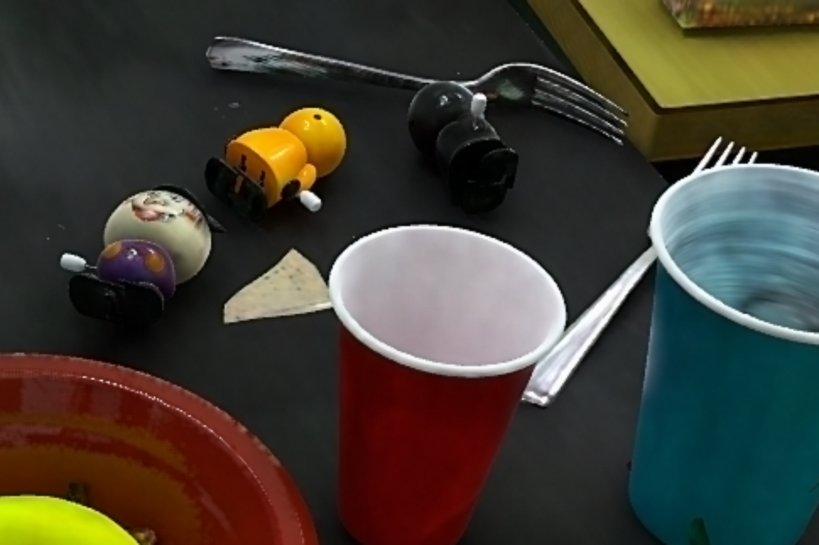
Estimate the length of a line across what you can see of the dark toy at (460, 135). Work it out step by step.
Actual size ≈ 6.0 cm
Edges: (424, 86), (504, 195)
Size in the image = √((504 - 424)² + (195 - 86)²) = 135 px
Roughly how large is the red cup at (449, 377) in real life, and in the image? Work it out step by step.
Actual size ≈ 10.9 cm
Edges: (444, 226), (456, 543)
Size in the image = √((456 - 444)² + (543 - 226)²) = 317 px
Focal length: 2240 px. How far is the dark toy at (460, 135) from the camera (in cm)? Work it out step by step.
Depth = focal length · actual size / size in the image = 2240 · 6.0 / 135 = 99.6 cm
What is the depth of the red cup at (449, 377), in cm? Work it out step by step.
Depth = focal length · actual size / size in the image = 2240 · 10.9 / 317 = 77.0 cm
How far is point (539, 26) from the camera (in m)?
2.48
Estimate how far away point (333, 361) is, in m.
0.85
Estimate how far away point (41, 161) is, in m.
0.94
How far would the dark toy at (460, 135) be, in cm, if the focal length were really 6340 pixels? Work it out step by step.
Depth = focal length · actual size / size in the image = 6340 · 6.0 / 135 = 281.8 cm
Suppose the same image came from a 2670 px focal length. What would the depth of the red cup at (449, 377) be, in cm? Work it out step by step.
Depth = focal length · actual size / size in the image = 2670 · 10.9 / 317 = 91.8 cm
